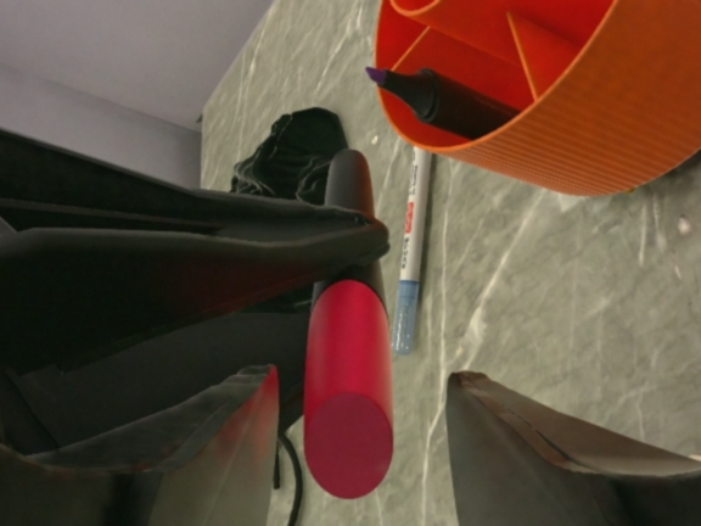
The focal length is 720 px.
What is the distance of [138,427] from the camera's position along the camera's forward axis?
8.2 centimetres

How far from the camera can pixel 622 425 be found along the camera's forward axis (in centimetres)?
28.7

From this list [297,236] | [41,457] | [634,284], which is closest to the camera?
[41,457]

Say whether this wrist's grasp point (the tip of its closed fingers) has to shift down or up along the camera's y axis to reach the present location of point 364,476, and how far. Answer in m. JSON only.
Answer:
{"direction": "down", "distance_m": 0.023}

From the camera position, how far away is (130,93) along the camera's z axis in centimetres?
84.2

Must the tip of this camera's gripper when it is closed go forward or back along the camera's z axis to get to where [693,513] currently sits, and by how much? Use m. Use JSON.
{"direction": "back", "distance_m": 0.080}

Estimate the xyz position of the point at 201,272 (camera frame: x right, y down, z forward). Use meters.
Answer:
(-0.025, 0.002, 0.121)

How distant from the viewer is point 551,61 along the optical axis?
0.248 m

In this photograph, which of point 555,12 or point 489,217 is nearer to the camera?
point 555,12

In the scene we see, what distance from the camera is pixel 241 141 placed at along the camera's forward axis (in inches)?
28.57

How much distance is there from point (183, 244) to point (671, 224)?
0.759ft

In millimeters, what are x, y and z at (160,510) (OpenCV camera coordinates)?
(-16, 21, 60)

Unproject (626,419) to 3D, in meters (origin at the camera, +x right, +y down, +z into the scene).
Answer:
(0.111, 0.063, 0.287)

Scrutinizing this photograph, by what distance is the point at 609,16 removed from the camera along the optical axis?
20.9 cm

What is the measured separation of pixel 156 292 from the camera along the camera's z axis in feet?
0.382

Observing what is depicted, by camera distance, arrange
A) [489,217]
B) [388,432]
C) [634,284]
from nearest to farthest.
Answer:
[388,432]
[634,284]
[489,217]

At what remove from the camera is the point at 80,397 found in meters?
0.151

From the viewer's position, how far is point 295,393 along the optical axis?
15.3cm

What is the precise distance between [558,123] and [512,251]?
0.428ft

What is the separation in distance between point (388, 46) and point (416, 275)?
0.140 m

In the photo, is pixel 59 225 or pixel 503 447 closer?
pixel 503 447

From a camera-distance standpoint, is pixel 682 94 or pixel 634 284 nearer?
pixel 682 94

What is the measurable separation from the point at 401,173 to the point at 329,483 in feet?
1.157

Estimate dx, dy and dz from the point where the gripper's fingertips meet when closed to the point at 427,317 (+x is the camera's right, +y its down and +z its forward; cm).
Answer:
(4.2, 1.6, 28.2)

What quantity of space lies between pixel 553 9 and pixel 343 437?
0.192m

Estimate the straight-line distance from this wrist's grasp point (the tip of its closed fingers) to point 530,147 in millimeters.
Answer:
148
